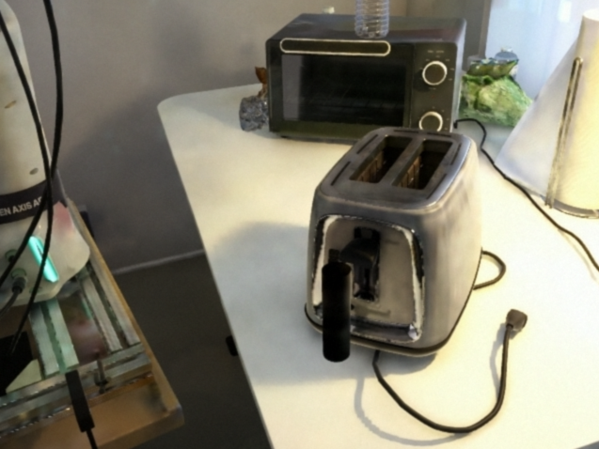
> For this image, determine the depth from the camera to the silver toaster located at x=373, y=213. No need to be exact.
~58 cm
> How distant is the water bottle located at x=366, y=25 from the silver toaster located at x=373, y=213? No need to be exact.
~58 cm
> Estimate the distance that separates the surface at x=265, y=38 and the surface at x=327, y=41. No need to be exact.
~90 cm
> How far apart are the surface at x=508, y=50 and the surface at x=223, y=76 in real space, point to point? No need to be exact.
~94 cm
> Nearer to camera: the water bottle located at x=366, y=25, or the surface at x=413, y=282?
the surface at x=413, y=282
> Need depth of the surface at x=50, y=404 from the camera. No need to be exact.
~64 cm
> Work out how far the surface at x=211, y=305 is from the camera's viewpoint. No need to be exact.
~193 cm
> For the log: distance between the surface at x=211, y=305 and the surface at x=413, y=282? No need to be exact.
~141 cm
